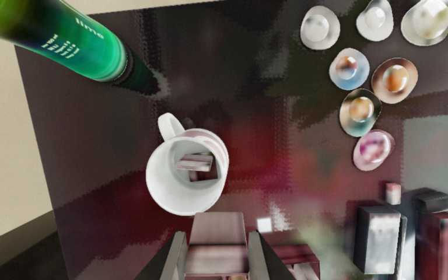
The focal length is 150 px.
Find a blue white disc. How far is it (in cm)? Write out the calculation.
Position in the image: (344, 71)
Edges: (334, 58), (364, 81)
Size in the image = sqrt((364 - 334)**2 + (81 - 58)**2) = 38 px
True size ~ 5.9 cm
Distance = focal length * true size / size in the image = 150 * 5.9 / 38 = 23.3 cm
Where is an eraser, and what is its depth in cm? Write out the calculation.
Position in the image: (394, 196)
Edges: (393, 183), (393, 204)
Size in the image = 204 - 183 = 21 px
True size ~ 3.5 cm
Distance = focal length * true size / size in the image = 150 * 3.5 / 21 = 25.0 cm
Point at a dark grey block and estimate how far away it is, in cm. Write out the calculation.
Position in the image: (439, 200)
Edges: (430, 193), (432, 212)
Size in the image = sqrt((432 - 430)**2 + (212 - 193)**2) = 19 px
True size ~ 3.1 cm
Distance = focal length * true size / size in the image = 150 * 3.1 / 19 = 24.5 cm
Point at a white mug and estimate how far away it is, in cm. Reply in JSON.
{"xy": [164, 172], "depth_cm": 21.3}
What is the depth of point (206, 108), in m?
0.243
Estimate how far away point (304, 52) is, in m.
0.236
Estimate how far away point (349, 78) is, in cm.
23.7
